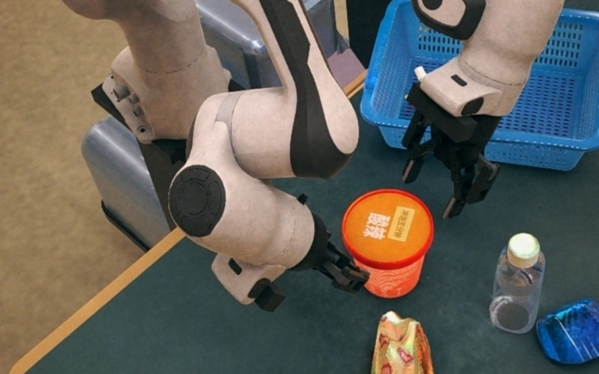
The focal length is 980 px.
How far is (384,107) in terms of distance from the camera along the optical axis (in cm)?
148.2

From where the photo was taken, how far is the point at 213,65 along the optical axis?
1.500 m

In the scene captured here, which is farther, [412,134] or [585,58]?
[585,58]

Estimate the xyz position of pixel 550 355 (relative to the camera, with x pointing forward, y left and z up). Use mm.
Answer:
(1255, -321, -216)

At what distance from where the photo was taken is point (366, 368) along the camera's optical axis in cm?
128.4

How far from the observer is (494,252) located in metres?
1.370

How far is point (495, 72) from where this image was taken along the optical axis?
1.149 m

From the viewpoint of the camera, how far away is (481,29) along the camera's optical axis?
3.748ft

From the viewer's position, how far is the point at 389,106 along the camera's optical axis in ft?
4.928

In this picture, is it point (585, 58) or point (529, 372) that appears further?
point (585, 58)

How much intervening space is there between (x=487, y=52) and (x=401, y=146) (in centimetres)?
35.2

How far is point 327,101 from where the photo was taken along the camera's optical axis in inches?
38.40

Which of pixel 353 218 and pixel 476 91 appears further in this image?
pixel 353 218

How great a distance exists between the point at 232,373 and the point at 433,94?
0.457 metres

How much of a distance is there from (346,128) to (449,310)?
0.433 meters

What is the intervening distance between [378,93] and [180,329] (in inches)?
17.76

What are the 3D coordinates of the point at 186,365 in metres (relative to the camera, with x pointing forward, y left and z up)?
(1.313, 0.152, -0.240)
